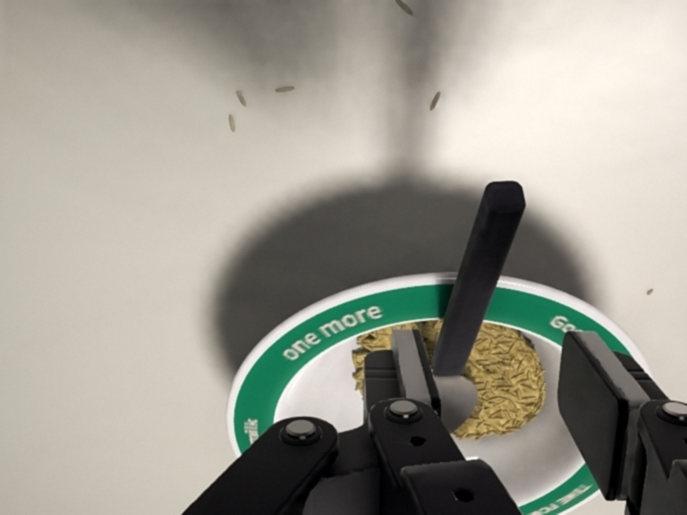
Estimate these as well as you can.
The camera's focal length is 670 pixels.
Q1. For this photo, is the black-handled spoon at pixel (459, 316) or the spot at pixel (582, 376) closer to the camera? Format: JSON
A1. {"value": "spot at pixel (582, 376)"}

Q2. Depth reading at the spot at pixel (622, 194) (inches)? Format: JSON
A2. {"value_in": 9.8}

Q3. How far from the camera would you say the spot at pixel (170, 133) is (inches)? Format: JSON
A3. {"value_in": 9.3}

Q4. How far away from the viewer does the spot at pixel (408, 88) sit (inches)? Format: JSON
A4. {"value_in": 8.8}

